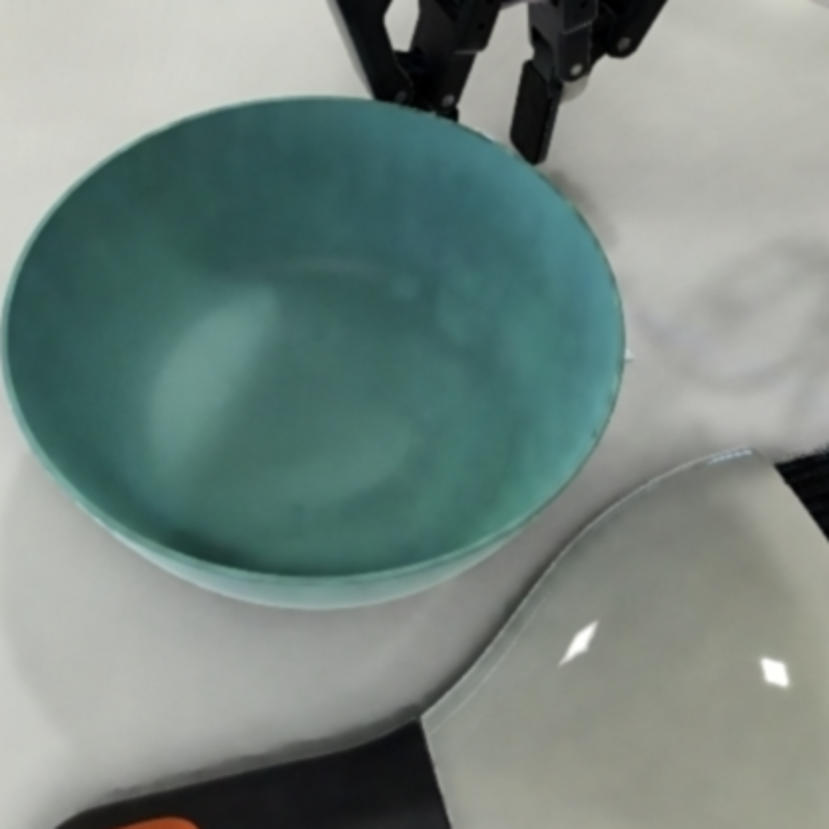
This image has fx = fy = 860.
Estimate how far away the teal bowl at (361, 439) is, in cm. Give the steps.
True size ~ 16.9 cm
Opposite edges: (117, 537), (508, 147)
Size in the image = sqrt((508 - 117)**2 + (537 - 147)**2) = 552 px
Distance from the camera = focal length * true size / size in the image = 860 * 16.9 / 552 = 26.3 cm
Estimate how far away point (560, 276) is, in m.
0.265
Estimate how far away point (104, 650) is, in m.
0.252
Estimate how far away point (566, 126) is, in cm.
37.8
